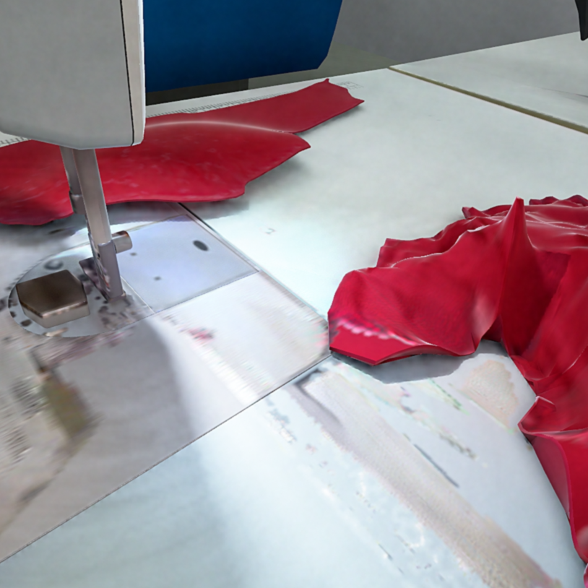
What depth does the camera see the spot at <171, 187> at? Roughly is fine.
The range from the camera to the spot at <171, 187> is 10 inches.
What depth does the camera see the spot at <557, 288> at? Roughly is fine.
The range from the camera to the spot at <557, 288> is 7 inches.
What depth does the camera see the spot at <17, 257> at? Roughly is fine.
The range from the camera to the spot at <17, 257> is 8 inches.
